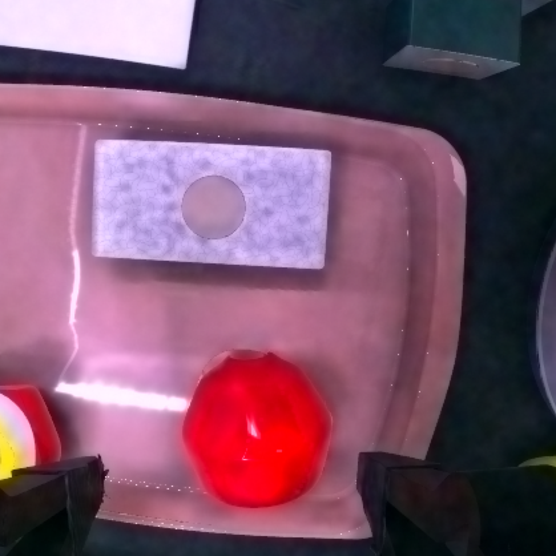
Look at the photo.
Quick one: depth of the red tomato? Measure in mm. Format: JSON
Answer: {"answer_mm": 195}
To pick up the grey-white block at (x=221, y=181), how wide is it across? Measure in mm. Format: JSON
Answer: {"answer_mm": 36}
Give me the range from the camera to the grey-white block at (x=221, y=181). Measure in mm. Format: JSON
Answer: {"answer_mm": 187}
In this image, is the red tomato narrower than 37 millimeters? Format: JSON
Answer: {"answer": false}
What size is the grey-white block at (x=221, y=181) along its longest edge? Measure in mm. Format: JSON
Answer: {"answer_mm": 71}
